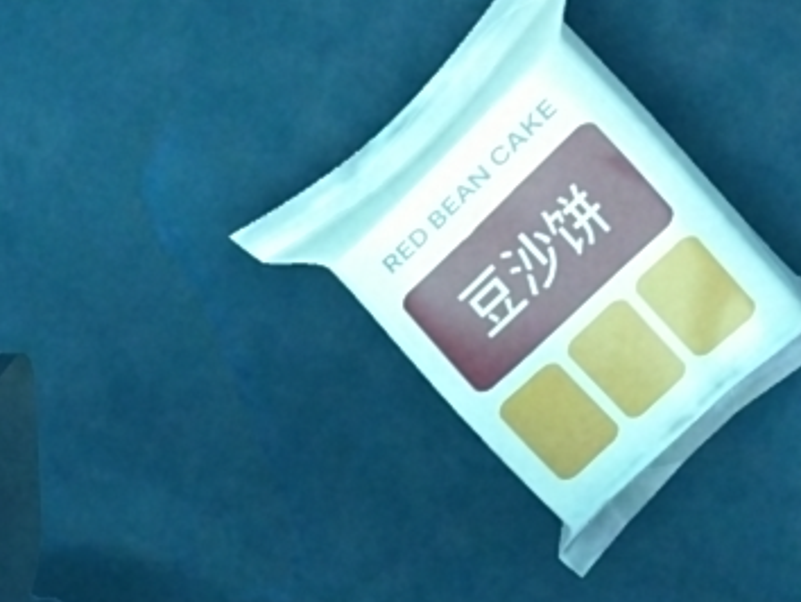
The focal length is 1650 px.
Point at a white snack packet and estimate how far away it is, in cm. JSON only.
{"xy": [625, 336], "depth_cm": 35.4}
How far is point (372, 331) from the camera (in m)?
0.384
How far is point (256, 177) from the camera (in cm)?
37.5
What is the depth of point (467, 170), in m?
0.345
